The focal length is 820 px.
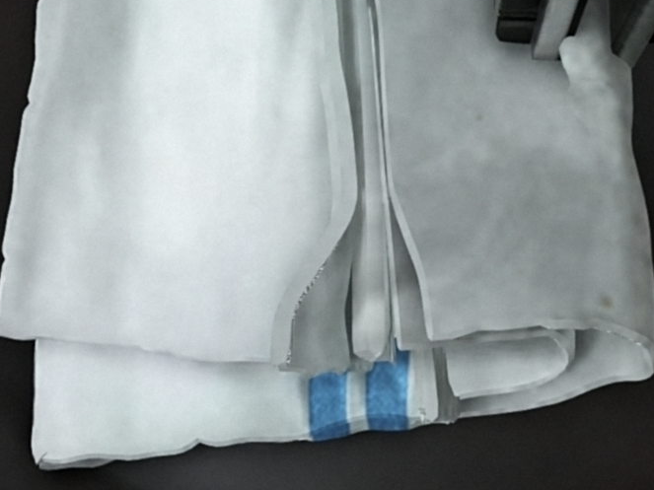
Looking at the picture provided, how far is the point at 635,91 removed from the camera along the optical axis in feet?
0.69

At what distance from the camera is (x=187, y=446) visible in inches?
8.02

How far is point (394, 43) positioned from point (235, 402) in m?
0.10

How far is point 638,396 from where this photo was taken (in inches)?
7.73

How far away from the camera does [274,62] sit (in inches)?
8.26

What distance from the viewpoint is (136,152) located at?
21.8 cm

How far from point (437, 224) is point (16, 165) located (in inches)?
4.81

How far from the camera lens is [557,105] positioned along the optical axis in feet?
0.47

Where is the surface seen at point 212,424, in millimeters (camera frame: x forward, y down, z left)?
(203, 41, 26)

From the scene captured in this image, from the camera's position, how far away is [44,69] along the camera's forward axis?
21.6 centimetres

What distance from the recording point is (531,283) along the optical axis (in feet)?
0.41

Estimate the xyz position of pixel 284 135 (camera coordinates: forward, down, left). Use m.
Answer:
(0.205, -0.027, 0.010)

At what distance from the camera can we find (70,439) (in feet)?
0.68

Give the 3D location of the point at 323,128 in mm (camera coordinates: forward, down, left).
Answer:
(203, -29, 1)

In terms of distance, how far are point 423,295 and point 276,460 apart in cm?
9.4
